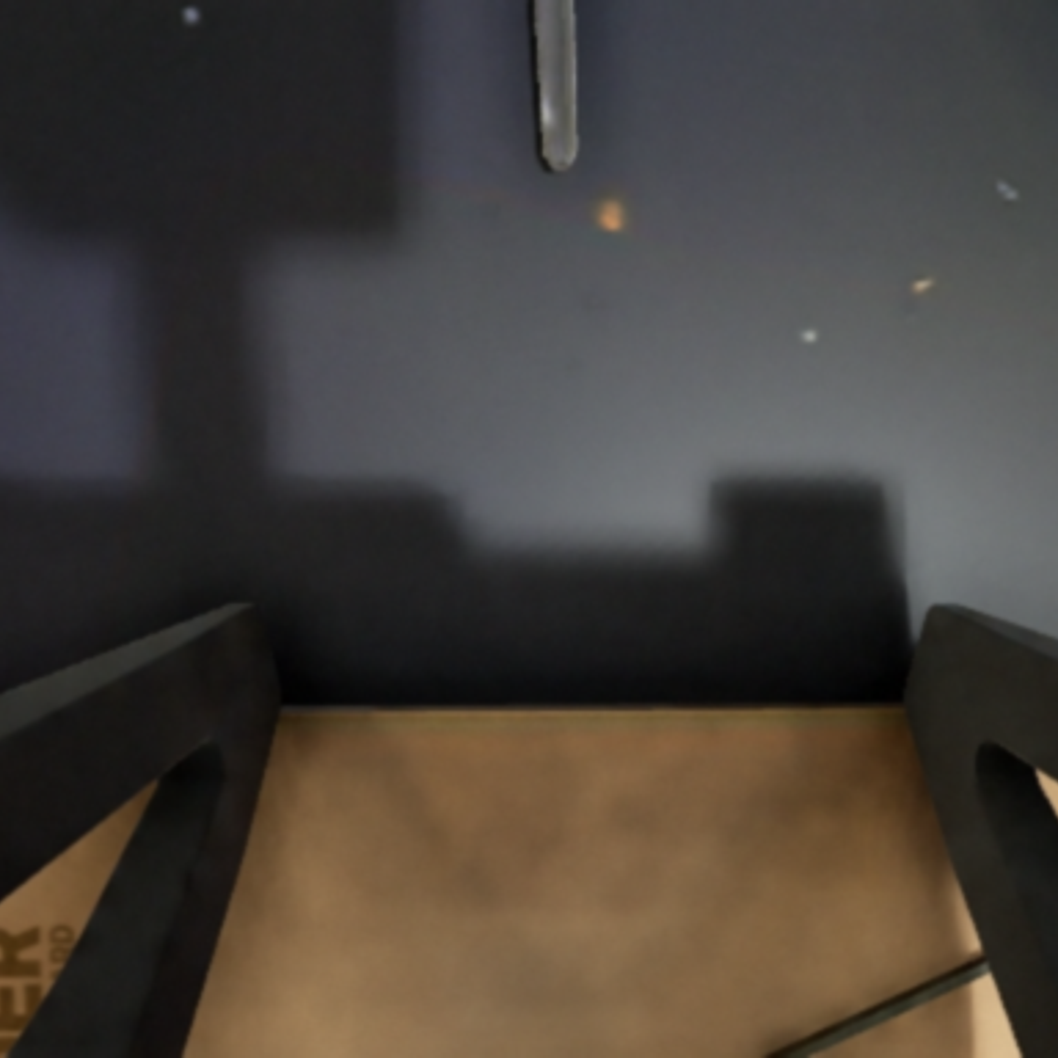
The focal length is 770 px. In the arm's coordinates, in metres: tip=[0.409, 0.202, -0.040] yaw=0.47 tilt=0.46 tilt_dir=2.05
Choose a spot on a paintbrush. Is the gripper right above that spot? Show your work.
Paintbrush: pixel (560, 103)
Where the gripper would land: (591, 643)
Offset right in the image: about -0.004 m
Offset up in the image: about 0.059 m
Image right, in the arm's axes = (cos(yaw), sin(yaw)) = (cos(0.47), sin(0.47)) = (0.892, 0.453)
Image up, in the arm's axes = (-sin(yaw), cos(yaw)) = (-0.453, 0.892)
Move = offset right * image right + offset up * image up = -0.004 * (0.892, 0.453) + 0.059 * (-0.453, 0.892) = (-0.030, 0.051) m
Goal = tip + move = (0.409, 0.202) + (-0.030, 0.051) = (0.379, 0.253) m
Distance to move = sqrt((-0.030)^2 + 0.051^2) = 0.059 m
Lined up (within 0.02 m)? 0.059 >= 0.02, so no
